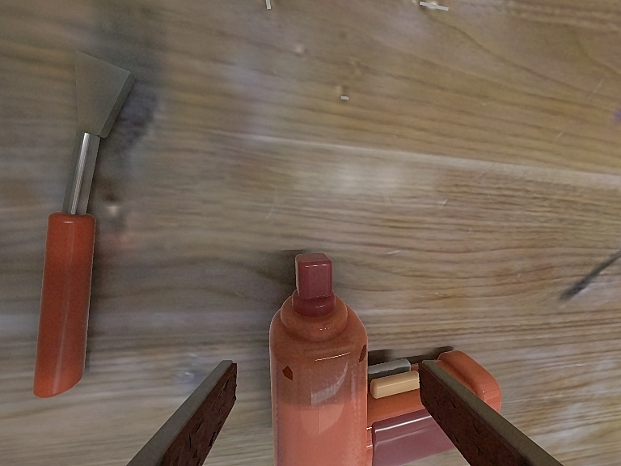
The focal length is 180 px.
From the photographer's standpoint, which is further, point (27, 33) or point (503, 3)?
point (503, 3)

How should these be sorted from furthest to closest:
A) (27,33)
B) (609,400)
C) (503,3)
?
(609,400) > (503,3) > (27,33)

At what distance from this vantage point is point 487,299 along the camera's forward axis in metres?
0.140

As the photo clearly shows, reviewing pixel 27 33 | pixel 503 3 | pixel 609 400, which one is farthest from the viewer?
pixel 609 400

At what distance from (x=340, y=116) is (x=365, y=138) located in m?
0.019

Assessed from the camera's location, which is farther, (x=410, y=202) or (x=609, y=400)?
(x=609, y=400)

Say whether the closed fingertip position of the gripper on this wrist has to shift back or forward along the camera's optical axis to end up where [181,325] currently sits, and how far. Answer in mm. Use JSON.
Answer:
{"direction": "forward", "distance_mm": 32}

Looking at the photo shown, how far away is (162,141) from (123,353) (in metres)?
0.131

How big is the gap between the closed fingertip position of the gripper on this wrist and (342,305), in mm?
33

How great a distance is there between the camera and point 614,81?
4.60 inches

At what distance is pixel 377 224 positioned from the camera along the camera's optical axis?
0.116 m

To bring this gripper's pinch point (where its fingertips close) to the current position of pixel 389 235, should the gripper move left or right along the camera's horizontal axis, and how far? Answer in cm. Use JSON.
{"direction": "right", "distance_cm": 4.4}

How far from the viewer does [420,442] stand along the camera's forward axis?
10.5 centimetres

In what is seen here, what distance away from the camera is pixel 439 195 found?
11.8 centimetres

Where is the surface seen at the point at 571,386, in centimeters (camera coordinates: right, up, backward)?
(25.3, -14.9, -17.4)

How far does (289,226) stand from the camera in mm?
109

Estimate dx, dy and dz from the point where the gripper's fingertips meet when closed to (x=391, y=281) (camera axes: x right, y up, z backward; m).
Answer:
(0.049, 0.034, -0.044)

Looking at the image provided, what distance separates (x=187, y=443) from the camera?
0.161 ft

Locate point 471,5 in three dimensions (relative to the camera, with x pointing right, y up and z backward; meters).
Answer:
(0.088, 0.124, -0.098)

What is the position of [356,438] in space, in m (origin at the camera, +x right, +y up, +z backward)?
(0.023, -0.100, -0.087)

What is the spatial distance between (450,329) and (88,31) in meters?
0.275

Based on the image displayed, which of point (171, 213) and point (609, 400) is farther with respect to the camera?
point (609, 400)

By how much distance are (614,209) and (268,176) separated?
26.0 cm

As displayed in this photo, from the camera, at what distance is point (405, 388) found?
0.367 ft

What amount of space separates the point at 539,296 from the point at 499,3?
202 mm

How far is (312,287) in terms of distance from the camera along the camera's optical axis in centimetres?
8.4

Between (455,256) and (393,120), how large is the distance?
0.337ft
